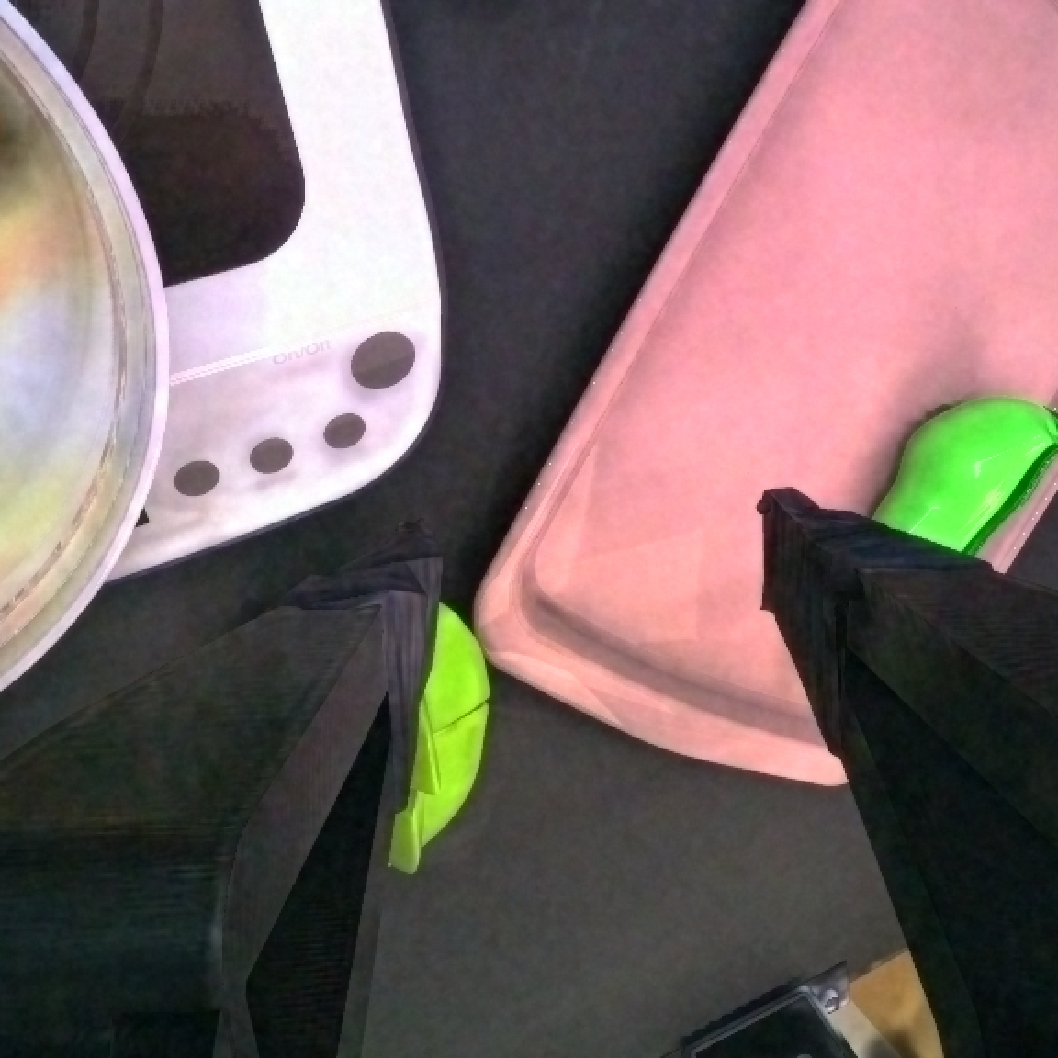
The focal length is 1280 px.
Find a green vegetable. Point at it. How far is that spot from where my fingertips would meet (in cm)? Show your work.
Where the fingertips would meet: pixel (600, 535), depth: about 14.9 cm
Green vegetable: pixel (961, 460), depth: about 32.3 cm
Forward = object depth - fingertip depth = 32.3 - 14.9 = 17.4 cm
Right of the fingertips: about 9.2 cm
Down from the fingertips: about -1.8 cm
Distance = sqrt(forward^2 + right^2 + down^2) = sqrt(17.4^2 + 9.2^2 + (-1.8)^2) = 19.8 cm
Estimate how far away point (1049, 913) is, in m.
0.11
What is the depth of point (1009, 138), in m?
0.32
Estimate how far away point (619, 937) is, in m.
0.37
